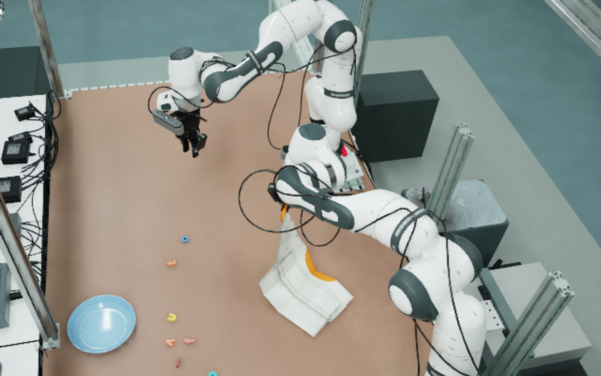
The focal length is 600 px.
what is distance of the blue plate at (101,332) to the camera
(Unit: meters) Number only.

1.83

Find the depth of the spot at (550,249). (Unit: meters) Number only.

3.17

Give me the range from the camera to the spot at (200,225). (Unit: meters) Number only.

2.15

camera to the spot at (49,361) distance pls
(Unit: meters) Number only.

1.76

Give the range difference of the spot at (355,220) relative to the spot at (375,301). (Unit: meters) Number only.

-0.66

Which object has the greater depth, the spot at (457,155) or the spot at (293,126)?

spot at (293,126)

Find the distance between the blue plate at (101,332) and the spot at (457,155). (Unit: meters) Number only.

1.31

